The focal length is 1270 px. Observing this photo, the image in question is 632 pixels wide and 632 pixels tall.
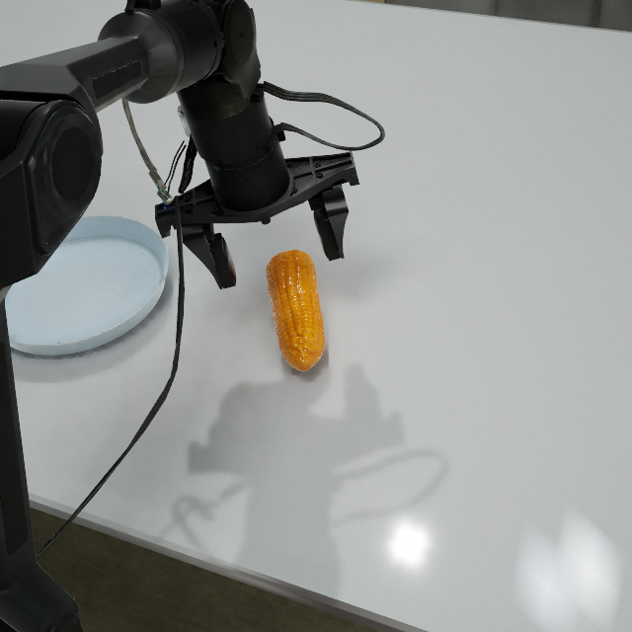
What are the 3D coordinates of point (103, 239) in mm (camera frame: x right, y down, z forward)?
(-202, -73, 1206)

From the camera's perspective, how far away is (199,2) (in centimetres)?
82.2

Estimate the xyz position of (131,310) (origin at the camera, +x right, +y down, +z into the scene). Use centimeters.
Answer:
(-16.2, -0.5, 112.0)

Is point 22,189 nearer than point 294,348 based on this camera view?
Yes

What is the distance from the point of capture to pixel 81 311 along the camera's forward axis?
113.0cm

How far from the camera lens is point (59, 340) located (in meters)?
1.105

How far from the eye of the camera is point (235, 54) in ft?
2.758

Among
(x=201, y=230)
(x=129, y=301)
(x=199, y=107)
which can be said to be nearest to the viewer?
(x=199, y=107)

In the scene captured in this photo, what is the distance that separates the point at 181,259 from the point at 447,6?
0.756 m

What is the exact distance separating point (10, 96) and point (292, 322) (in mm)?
409

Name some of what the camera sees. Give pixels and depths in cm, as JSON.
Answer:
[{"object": "orange corn", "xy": [289, 314], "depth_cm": 102.9}]

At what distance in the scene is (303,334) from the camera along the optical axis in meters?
1.014

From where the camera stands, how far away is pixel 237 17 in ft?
2.754

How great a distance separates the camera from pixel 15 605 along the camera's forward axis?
667mm

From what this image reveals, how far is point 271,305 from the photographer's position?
1.068 m

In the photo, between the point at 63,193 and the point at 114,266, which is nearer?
the point at 63,193

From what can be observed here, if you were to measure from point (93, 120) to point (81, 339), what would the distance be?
1.421 ft

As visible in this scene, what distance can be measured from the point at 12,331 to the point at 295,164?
324 millimetres
